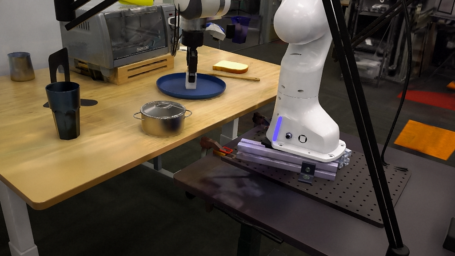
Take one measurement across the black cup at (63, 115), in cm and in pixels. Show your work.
Real span ≈ 14.4 cm
Opposite edges: (62, 81), (64, 139)
Apparent span = √((64 - 62)² + (139 - 81)²) = 58 px
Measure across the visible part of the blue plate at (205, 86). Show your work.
Real span ≈ 24.5 cm
Opposite edges: (156, 85), (225, 87)
Apparent span = √((225 - 156)² + (87 - 85)²) = 69 px
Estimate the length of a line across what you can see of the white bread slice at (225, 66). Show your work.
Real span ≈ 14.1 cm
Opposite edges: (214, 64), (247, 70)
Apparent span = √((247 - 214)² + (70 - 64)²) = 34 px
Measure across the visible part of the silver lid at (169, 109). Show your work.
Real span ≈ 12.0 cm
Opposite edges: (140, 109), (186, 109)
Apparent span = 186 - 140 = 46 px
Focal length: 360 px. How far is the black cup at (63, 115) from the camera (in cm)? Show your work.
Distance = focal length × real span / apparent span = 360 × 14.4 / 58 = 89.4 cm
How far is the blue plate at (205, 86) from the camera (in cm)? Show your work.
Distance = focal length × real span / apparent span = 360 × 24.5 / 69 = 127.8 cm
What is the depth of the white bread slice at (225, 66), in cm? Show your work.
Distance = focal length × real span / apparent span = 360 × 14.1 / 34 = 149.3 cm
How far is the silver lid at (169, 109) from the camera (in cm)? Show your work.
Distance = focal length × real span / apparent span = 360 × 12.0 / 46 = 93.9 cm
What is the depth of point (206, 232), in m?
1.82
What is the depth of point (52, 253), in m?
1.62
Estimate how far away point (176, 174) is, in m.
0.95
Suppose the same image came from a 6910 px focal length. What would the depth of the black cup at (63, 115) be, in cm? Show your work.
Distance = focal length × real span / apparent span = 6910 × 14.4 / 58 = 1715.6 cm
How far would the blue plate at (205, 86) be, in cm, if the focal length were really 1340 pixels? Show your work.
Distance = focal length × real span / apparent span = 1340 × 24.5 / 69 = 475.8 cm
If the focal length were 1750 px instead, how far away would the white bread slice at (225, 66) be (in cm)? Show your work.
Distance = focal length × real span / apparent span = 1750 × 14.1 / 34 = 725.7 cm
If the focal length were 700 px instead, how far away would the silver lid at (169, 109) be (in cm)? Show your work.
Distance = focal length × real span / apparent span = 700 × 12.0 / 46 = 182.6 cm
